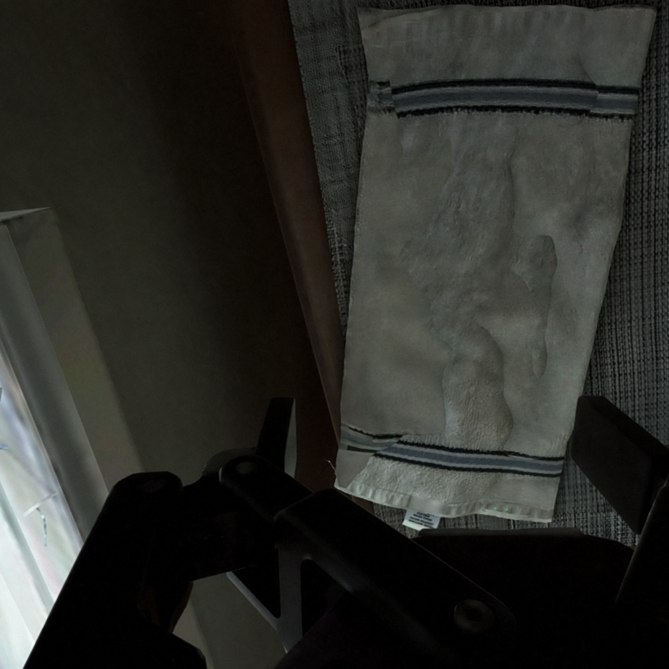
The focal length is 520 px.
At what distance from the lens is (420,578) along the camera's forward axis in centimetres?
7.5

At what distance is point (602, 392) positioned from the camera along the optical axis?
1.126 feet

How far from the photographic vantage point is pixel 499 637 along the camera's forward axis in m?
0.066

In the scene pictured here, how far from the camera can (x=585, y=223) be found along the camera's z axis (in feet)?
0.994

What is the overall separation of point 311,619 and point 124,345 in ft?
0.706

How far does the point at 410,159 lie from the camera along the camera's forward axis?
1.009 ft

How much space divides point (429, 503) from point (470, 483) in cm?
3.2

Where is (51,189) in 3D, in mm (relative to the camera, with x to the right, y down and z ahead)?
(-131, -67, 240)

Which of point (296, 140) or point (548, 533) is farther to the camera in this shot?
point (296, 140)

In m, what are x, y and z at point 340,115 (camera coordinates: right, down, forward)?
(0.004, -0.130, 0.308)

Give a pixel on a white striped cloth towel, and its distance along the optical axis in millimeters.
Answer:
(434, 401), 352 millimeters

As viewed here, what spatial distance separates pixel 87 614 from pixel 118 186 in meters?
0.270

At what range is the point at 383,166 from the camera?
12.16 inches

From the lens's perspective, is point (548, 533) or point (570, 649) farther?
point (548, 533)

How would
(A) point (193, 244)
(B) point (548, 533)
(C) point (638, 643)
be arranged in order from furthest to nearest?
(A) point (193, 244)
(B) point (548, 533)
(C) point (638, 643)

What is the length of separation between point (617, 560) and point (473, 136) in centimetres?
25.9

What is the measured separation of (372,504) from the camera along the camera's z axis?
1.282ft

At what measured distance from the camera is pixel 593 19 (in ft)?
0.891
